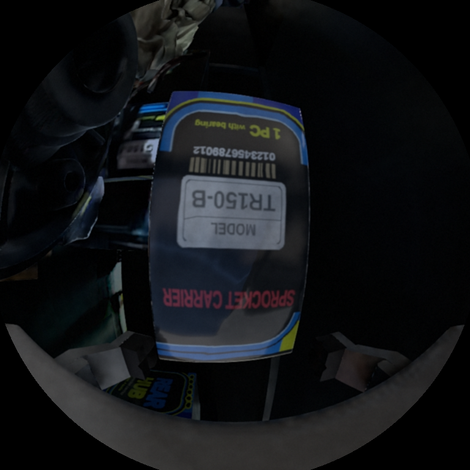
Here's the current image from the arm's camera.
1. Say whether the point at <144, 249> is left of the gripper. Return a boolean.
True
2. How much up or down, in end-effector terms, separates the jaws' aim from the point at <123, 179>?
101 mm up.
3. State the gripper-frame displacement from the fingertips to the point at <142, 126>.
75 mm left; 148 mm up; 33 mm forward.
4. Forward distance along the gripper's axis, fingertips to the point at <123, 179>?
Approx. 35 mm.
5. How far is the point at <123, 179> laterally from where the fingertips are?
84 mm left.
